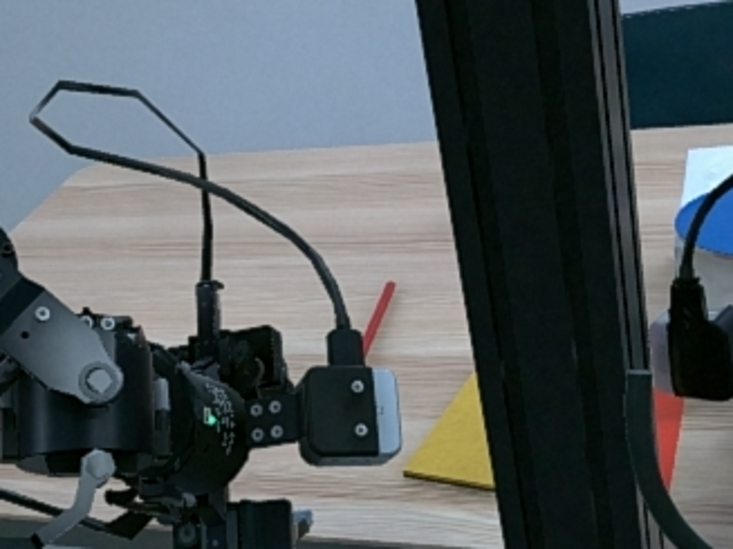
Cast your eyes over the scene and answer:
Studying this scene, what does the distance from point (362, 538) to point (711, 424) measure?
0.225 m

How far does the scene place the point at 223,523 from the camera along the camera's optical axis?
59.9 cm

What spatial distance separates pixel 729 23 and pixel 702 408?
22.64 inches

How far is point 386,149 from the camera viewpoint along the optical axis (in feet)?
4.212

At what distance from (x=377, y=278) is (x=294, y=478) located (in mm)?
266

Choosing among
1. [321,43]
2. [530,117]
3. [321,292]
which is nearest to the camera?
[530,117]

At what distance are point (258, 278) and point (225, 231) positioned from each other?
116 millimetres

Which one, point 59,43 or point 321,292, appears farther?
point 59,43

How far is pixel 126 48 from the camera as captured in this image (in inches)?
63.84

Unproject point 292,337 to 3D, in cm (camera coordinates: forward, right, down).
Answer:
(97.2, -5.7, 4.8)

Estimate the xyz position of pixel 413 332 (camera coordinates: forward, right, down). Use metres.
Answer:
(0.946, 0.035, 0.043)

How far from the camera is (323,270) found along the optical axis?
1.963 feet

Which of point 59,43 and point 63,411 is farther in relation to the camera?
point 59,43

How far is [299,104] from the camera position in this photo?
5.729 feet

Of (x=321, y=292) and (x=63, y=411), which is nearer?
(x=63, y=411)

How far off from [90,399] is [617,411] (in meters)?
0.207

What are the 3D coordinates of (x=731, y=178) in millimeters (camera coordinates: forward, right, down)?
(623, 174, -46)

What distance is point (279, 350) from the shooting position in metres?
0.634

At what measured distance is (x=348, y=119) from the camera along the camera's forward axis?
1.785 m

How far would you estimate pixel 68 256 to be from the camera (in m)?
1.186

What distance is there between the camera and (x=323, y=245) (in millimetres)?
1109

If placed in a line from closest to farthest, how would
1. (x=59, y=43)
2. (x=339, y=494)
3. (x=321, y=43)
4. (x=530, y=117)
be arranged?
(x=530, y=117) < (x=339, y=494) < (x=59, y=43) < (x=321, y=43)

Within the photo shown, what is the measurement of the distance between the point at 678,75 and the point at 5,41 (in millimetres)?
807
